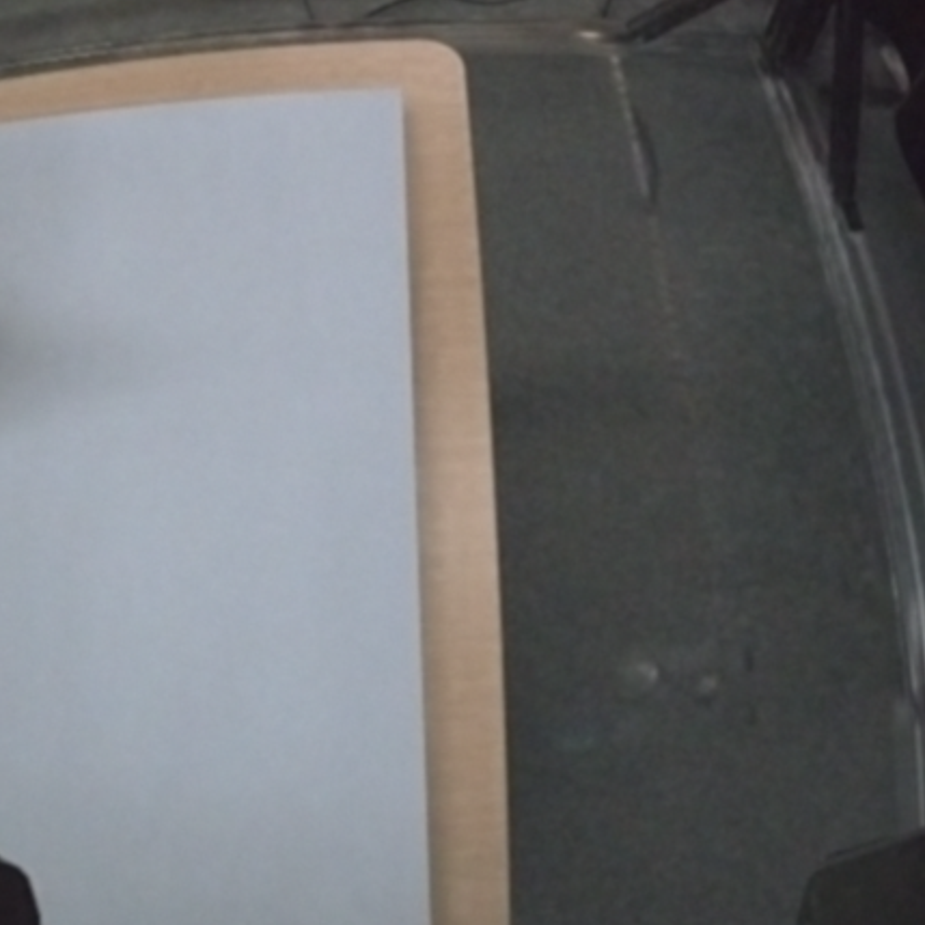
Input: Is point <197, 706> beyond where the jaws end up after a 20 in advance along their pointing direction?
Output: no
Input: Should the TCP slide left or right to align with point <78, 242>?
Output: I'd say left.
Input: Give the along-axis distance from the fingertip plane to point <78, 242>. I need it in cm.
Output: Around 38 cm to go.
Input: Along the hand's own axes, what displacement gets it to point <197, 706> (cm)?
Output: It's 10 cm to the left, 13 cm down and 26 cm forward.
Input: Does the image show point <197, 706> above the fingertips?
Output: Yes.
